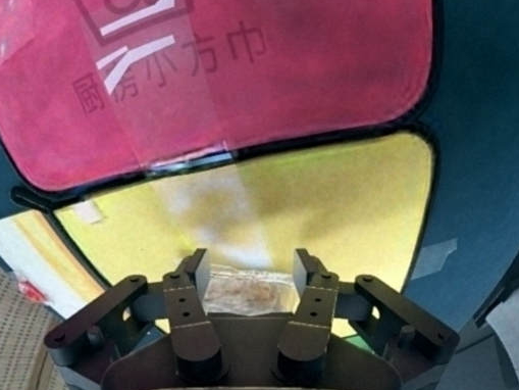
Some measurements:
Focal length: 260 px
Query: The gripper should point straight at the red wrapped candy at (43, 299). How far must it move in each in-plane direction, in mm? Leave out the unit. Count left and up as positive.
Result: (271, -93)
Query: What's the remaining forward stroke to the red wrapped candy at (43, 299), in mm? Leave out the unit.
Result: 67
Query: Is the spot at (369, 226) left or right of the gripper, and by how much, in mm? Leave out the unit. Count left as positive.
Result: -85
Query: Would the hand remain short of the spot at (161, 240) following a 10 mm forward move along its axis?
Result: Yes.
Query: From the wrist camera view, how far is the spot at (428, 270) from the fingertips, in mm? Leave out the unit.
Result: 196
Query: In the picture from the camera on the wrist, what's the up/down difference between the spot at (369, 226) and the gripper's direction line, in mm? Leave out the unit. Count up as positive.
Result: 17
